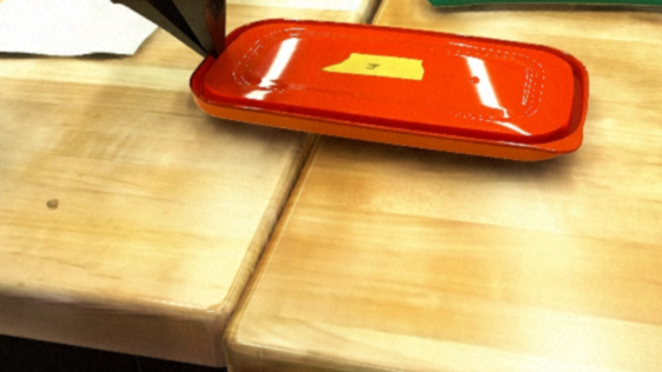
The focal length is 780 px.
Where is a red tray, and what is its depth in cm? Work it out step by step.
Pixel: (258, 57)
Edges: (201, 61), (587, 109)
Size in pixels = √((587 − 201)² + (109 − 61)²) = 389 px
Physical size ≈ 24.6 cm
Depth = focal length × physical size ÷ size in pixels = 780 × 24.6 ÷ 389 = 49.3 cm
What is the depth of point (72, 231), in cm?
41.0
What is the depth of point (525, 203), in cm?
41.4
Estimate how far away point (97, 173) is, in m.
0.450
